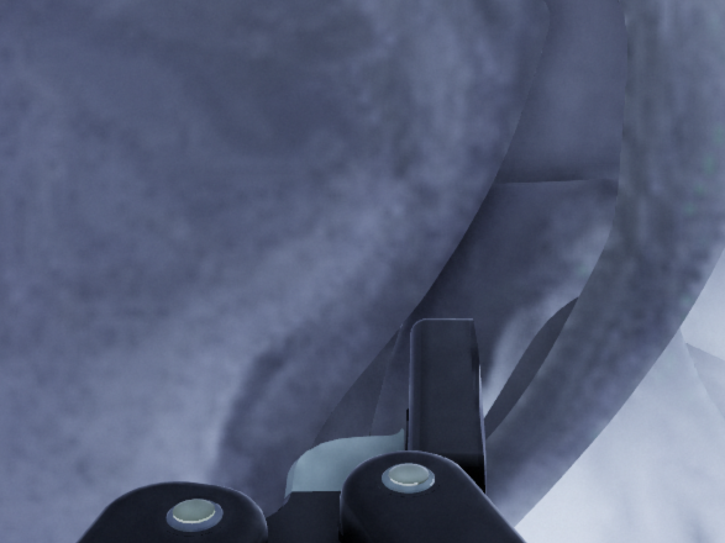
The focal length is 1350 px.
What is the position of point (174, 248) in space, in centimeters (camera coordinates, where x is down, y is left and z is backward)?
(-0.4, 3.1, -22.5)

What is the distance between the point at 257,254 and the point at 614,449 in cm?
7.9

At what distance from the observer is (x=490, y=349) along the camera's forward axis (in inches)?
9.36

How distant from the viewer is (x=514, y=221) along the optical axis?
9.04 inches

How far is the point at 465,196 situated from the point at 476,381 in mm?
70

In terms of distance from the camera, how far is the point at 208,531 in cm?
11.3

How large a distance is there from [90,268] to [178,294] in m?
0.018

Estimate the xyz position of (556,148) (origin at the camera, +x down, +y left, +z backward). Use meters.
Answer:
(-0.023, -0.037, -0.254)

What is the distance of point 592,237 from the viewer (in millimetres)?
235

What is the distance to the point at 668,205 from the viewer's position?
0.584 feet

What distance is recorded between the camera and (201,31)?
21.5cm

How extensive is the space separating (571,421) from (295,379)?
0.062m

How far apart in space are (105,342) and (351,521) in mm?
128

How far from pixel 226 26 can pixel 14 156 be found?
0.154 feet

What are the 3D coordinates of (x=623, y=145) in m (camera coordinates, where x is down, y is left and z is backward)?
(-0.017, -0.036, -0.182)

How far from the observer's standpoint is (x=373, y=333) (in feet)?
0.729

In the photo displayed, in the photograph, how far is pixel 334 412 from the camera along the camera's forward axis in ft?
0.900

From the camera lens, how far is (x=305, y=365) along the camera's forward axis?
22.7 centimetres
